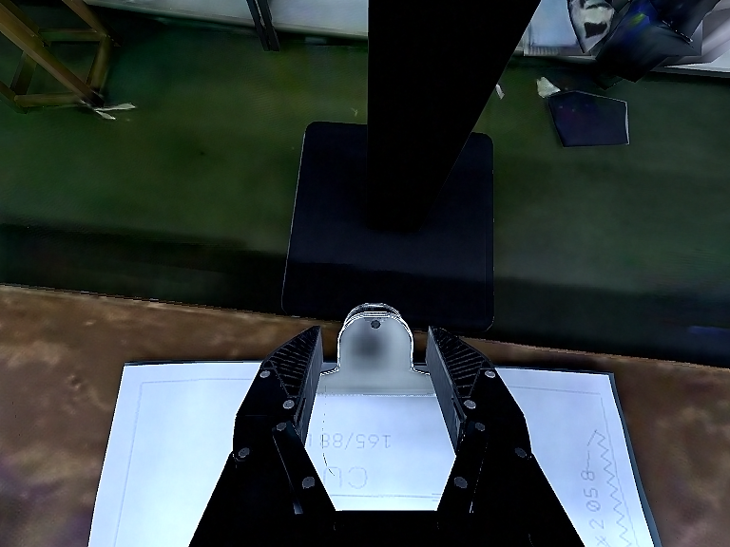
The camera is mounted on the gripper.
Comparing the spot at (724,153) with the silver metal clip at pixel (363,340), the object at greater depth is the spot at (724,153).
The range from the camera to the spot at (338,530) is 3 inches.
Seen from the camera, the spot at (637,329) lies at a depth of 40 inches.
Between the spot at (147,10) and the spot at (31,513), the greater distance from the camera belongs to the spot at (147,10).
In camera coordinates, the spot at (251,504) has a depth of 4 inches.
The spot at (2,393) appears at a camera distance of 9 inches.
